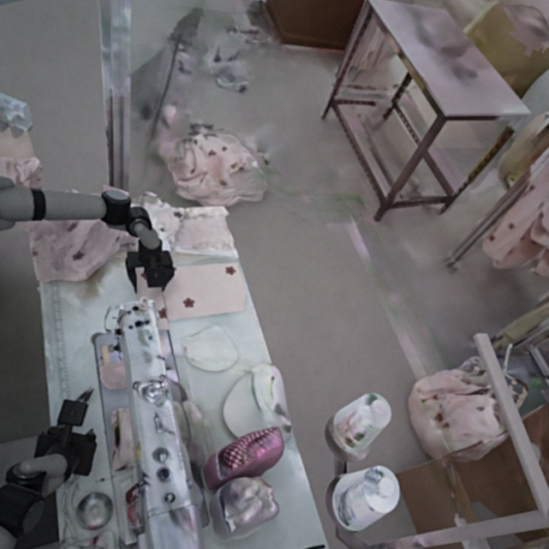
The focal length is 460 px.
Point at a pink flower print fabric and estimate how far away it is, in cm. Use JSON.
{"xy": [212, 286], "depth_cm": 129.7}
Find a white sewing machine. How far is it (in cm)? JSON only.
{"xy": [149, 380], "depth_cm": 89.2}
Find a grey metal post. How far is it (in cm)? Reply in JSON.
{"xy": [119, 105], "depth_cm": 124.6}
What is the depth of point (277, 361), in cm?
211.6
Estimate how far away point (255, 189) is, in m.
2.52
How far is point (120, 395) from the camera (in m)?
1.07
